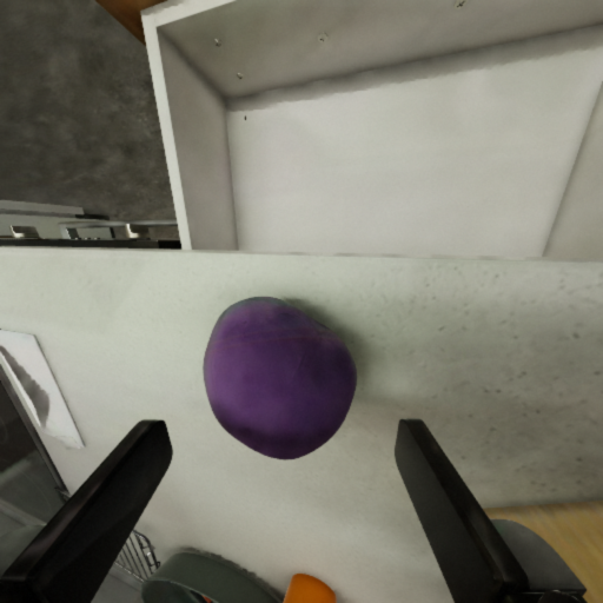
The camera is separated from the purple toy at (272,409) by 8.1 centimeters.
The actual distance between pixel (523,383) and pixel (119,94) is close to 174.9 centimeters.
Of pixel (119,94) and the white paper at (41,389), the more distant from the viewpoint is pixel (119,94).
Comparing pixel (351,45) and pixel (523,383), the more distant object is pixel (351,45).
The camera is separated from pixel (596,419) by 10.4 centimeters.
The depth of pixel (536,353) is 10.2 centimeters.
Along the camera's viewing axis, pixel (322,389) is 8.6 centimeters out.
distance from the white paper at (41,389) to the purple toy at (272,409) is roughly 36.4 centimeters
